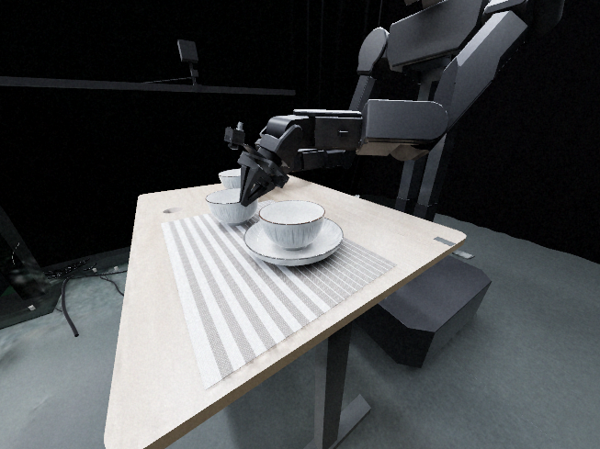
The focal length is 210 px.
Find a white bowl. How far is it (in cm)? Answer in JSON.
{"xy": [293, 230], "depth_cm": 31.7}
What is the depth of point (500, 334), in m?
0.967
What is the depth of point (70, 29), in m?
1.043
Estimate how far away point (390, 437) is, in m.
0.648
